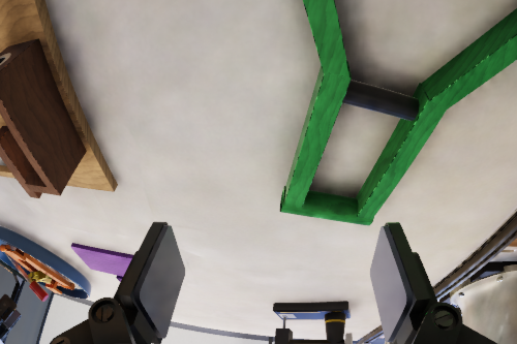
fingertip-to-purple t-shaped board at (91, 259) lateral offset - left: 0.268 m
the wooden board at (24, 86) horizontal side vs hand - left
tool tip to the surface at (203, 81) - 0.085 m
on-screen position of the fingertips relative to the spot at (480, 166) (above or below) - below
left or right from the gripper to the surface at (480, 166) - right
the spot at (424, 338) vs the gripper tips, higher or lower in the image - lower
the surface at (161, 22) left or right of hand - left
